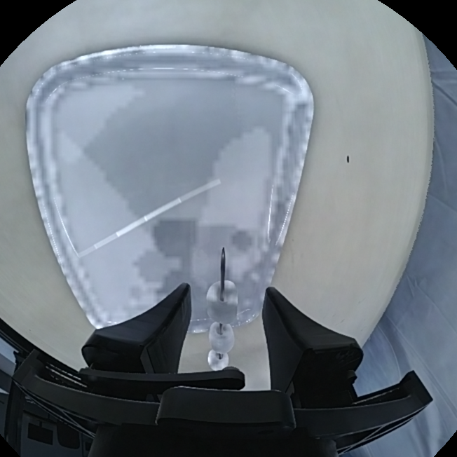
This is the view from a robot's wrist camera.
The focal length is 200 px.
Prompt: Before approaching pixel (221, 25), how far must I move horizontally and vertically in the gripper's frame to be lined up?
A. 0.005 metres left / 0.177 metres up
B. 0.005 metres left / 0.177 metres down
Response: A. 0.005 metres left / 0.177 metres up

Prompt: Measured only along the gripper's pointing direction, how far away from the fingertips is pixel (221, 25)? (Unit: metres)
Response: 0.015 metres

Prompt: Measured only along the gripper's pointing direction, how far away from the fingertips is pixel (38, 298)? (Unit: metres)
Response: 0.017 metres

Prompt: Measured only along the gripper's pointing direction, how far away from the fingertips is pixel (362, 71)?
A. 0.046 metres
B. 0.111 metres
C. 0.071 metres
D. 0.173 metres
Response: A. 0.046 metres

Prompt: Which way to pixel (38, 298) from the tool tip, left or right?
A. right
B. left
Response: B. left

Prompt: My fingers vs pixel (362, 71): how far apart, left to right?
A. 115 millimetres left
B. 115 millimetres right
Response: B. 115 millimetres right

